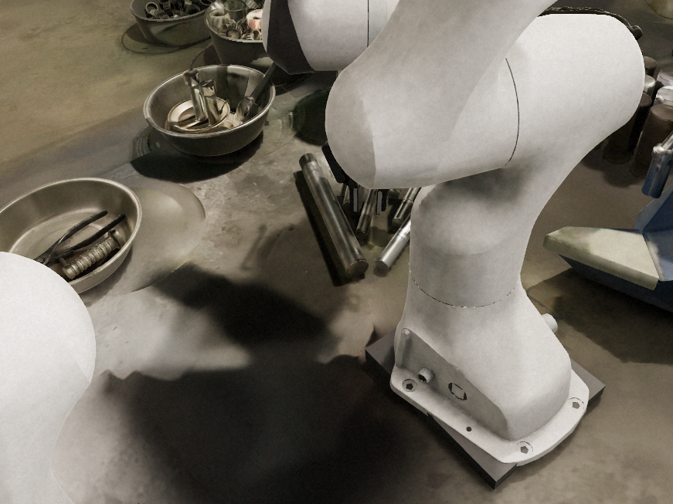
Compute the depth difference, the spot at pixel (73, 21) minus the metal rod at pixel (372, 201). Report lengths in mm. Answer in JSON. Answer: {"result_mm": 552}
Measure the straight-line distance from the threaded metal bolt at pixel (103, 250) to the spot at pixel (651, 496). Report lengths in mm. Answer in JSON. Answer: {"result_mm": 730}
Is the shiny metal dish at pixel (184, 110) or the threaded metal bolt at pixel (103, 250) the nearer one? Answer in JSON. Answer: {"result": "threaded metal bolt"}
